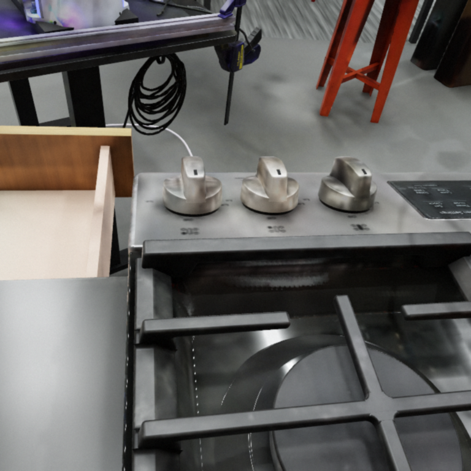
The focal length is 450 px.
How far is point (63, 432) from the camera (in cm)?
30.8
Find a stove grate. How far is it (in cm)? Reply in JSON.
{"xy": [159, 333], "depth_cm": 25.6}
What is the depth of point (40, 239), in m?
0.60
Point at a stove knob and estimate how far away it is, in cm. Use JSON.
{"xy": [194, 187], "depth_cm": 35.3}
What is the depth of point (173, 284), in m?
0.32
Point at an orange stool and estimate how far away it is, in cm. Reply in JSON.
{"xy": [352, 15], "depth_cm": 191.9}
